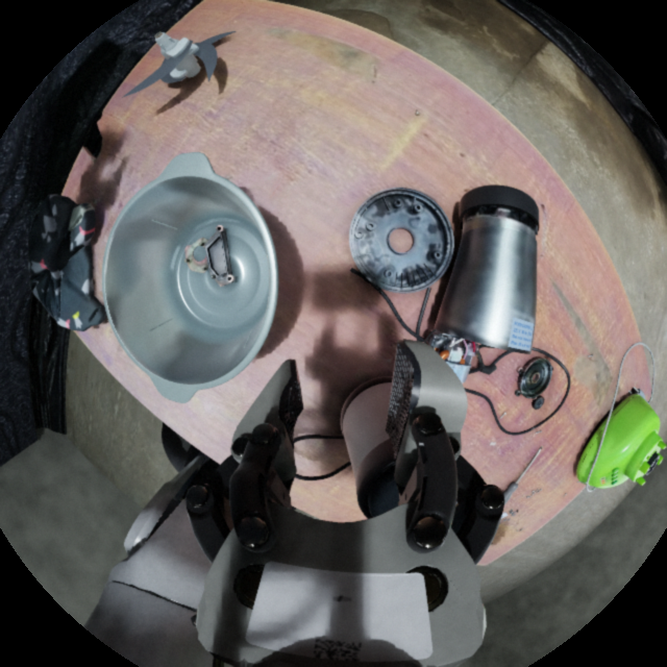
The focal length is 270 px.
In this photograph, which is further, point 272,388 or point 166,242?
point 166,242

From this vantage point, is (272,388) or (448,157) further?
(448,157)

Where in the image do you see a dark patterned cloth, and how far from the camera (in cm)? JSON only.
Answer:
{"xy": [58, 246], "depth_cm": 21.3}

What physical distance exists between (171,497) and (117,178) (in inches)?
19.59

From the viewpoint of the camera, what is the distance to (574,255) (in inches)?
9.38

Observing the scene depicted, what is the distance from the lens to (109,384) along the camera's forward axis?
3.732 feet

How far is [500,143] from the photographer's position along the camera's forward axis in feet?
0.694

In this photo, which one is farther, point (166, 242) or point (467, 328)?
point (166, 242)

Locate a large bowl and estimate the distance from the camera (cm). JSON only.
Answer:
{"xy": [148, 238], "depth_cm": 20.9}

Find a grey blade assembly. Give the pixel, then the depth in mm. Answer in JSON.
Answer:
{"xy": [211, 60], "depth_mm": 165}

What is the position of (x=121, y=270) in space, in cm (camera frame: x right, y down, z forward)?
(-20.4, -6.1, 19.4)

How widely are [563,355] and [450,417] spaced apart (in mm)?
343

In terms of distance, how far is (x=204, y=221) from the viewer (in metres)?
0.247

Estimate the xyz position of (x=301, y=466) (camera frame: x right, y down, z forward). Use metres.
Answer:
(-0.044, 0.182, 0.332)

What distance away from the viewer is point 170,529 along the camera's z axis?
0.229 metres

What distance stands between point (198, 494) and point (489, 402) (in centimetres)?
33.0

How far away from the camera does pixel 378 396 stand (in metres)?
0.248

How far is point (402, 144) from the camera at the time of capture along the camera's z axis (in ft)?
0.735

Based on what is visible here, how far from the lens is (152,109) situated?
21.0 cm

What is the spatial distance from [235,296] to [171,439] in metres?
0.791

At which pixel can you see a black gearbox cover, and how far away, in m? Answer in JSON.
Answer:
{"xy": [533, 389], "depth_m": 0.283}
